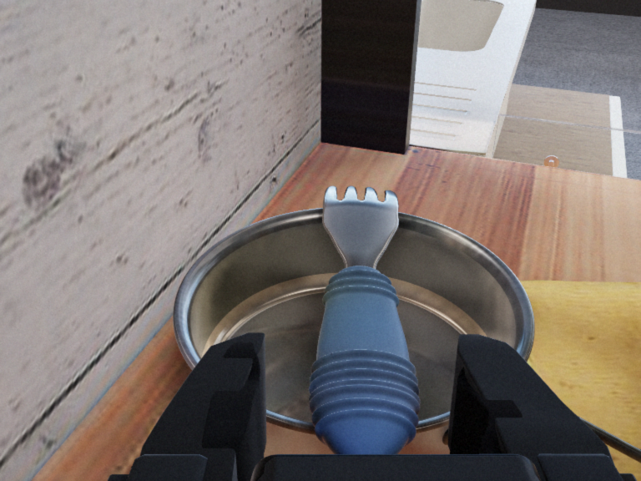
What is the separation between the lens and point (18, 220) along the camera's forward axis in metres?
0.15

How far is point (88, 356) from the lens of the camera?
0.625 feet

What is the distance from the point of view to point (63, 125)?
0.533 feet

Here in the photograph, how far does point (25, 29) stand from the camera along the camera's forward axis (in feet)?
0.48

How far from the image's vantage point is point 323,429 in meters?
0.14

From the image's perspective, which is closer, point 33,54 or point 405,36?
point 33,54

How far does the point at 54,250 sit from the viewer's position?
0.551 ft

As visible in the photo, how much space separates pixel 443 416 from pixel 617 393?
0.237ft

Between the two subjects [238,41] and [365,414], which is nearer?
[365,414]

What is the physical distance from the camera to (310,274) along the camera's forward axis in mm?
243

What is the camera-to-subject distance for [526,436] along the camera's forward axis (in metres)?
0.11

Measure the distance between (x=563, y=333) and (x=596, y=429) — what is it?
0.215 ft

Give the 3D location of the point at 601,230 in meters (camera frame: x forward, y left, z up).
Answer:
(0.283, -0.118, 0.004)

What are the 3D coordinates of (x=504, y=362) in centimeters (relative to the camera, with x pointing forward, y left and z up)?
(12.9, -3.5, -2.3)

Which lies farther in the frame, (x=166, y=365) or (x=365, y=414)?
(x=166, y=365)

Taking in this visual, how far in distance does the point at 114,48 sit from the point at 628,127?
1.88 metres

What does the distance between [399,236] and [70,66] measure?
0.392 feet
